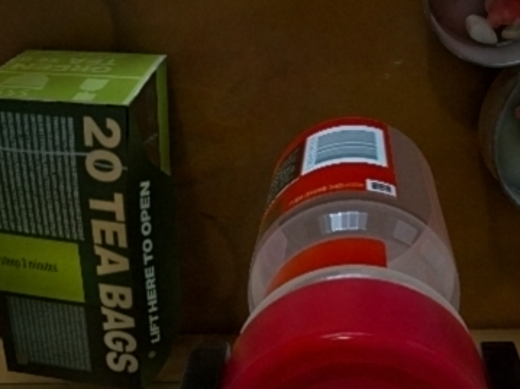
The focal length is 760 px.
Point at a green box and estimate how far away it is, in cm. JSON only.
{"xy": [93, 195], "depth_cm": 31.2}
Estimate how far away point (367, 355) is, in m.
0.13
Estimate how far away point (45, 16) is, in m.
0.36
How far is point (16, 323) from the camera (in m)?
0.35
